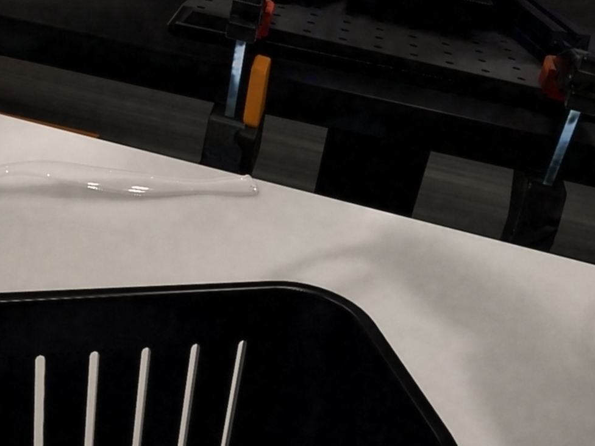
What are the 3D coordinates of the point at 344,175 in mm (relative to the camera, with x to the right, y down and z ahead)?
(36, -37, 602)

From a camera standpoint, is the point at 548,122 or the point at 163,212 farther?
the point at 548,122

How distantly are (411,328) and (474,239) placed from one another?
104 millimetres

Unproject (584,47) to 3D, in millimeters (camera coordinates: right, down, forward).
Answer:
(208, -128, 570)

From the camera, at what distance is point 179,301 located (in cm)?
14.8

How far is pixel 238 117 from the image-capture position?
494 mm

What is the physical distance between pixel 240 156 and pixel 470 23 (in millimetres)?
228

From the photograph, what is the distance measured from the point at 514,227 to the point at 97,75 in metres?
0.288

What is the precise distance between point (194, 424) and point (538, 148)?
38.5cm

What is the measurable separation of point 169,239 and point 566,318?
19.5 centimetres

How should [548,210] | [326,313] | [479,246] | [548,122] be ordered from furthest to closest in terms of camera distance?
[548,122] > [548,210] > [479,246] > [326,313]

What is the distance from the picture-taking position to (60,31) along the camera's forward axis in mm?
500

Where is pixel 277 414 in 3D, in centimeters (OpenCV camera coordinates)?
(-0.4, 4.2, 17.0)

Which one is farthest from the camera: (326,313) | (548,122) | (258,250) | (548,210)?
(548,122)

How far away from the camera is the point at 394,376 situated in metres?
0.137

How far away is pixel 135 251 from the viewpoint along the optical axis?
1.173 ft

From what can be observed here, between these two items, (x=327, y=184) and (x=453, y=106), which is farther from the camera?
(x=327, y=184)

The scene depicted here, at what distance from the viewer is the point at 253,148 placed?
0.486 metres

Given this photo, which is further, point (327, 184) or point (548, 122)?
point (327, 184)

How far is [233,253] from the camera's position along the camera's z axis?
372 mm

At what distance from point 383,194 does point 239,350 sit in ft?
1.044

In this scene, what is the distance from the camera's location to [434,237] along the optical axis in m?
0.423

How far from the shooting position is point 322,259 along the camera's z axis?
1.254 ft
